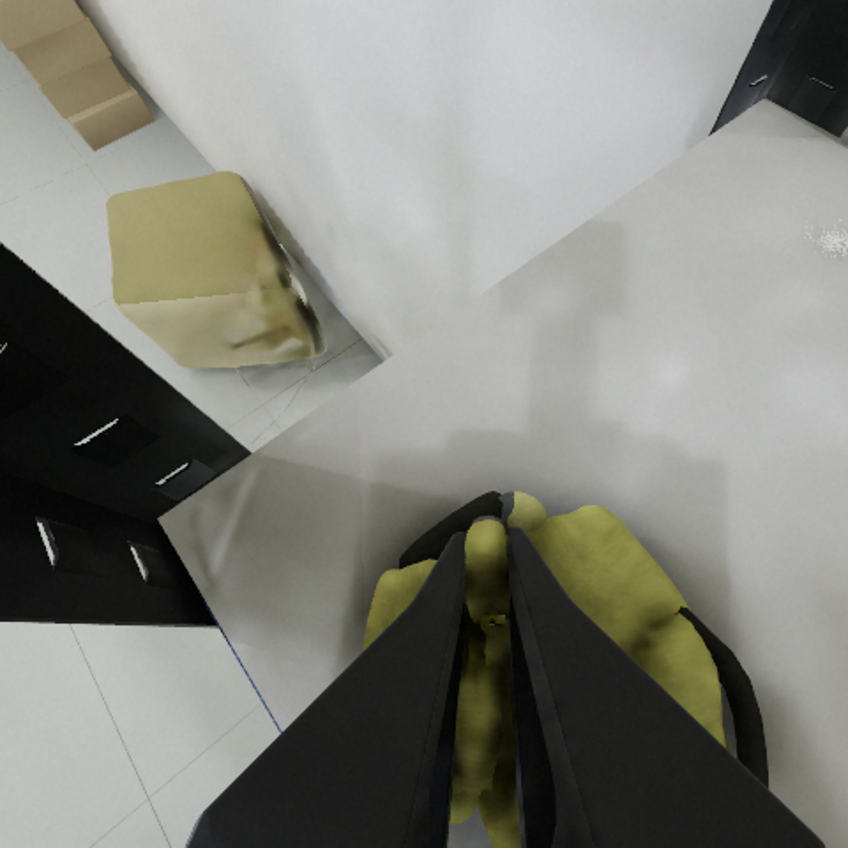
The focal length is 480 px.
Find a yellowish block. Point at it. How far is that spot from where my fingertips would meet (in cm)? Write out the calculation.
Where the fingertips would meet: pixel (487, 552), depth ~ 11.5 cm
Yellowish block: pixel (170, 267), depth ~ 107.1 cm
Forward = object depth - fingertip depth = 107.1 - 11.5 = 95.6 cm
Right of the fingertips ~ -66.3 cm
Down from the fingertips ~ -38.0 cm
Distance = sqrt(forward**2 + right**2 + down**2) = sqrt(95.6**2 + (-66.3)**2 + (-38.0)**2) = 122.4 cm
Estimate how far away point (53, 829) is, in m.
0.914
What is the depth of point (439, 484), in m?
0.149
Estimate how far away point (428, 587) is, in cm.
8.5
